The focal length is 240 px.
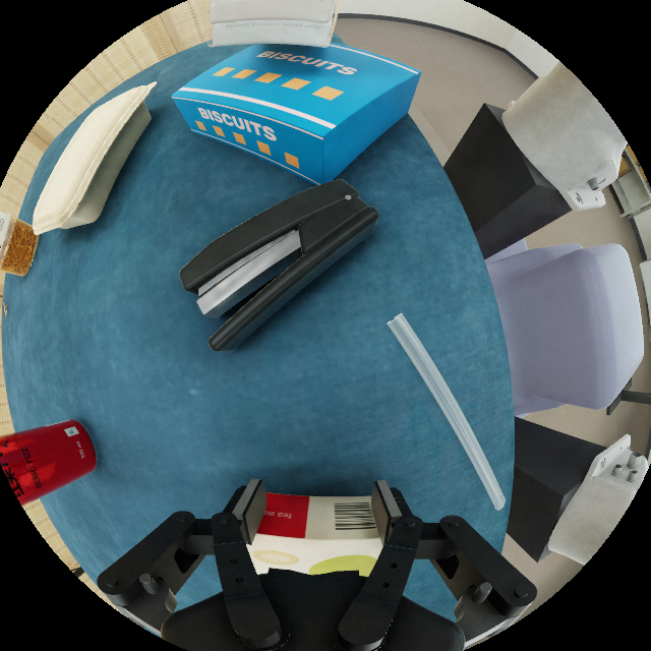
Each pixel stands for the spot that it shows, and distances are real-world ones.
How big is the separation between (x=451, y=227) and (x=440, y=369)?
0.337ft

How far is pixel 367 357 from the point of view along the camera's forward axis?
14.5cm

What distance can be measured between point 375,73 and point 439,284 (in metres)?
0.170

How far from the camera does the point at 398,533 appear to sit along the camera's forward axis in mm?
69

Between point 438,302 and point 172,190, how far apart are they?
0.744ft

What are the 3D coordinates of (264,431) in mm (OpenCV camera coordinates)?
(-38, 68, 142)

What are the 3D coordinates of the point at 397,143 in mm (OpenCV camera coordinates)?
(60, -152, 159)

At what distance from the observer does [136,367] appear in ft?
0.473

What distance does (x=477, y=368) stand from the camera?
0.145 meters

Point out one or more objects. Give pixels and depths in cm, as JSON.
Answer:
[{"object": "beige lidded food container", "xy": [126, 136], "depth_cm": 14.0}, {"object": "straw", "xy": [428, 375], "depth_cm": 13.5}, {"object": "black stapler", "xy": [287, 233], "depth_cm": 12.9}, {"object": "red soda can", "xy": [75, 434], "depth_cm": 11.8}, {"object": "blue snack box", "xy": [304, 106], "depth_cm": 10.4}]

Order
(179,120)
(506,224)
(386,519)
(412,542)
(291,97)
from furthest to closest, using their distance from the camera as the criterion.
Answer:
(506,224), (179,120), (291,97), (386,519), (412,542)

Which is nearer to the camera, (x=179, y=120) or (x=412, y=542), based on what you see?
(x=412, y=542)

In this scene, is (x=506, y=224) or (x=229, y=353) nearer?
(x=229, y=353)

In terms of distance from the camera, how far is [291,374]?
14.5cm

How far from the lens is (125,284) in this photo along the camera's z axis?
0.149 metres

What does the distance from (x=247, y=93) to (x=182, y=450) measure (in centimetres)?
25.7

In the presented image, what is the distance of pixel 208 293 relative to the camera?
0.410ft

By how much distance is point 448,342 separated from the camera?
146 mm
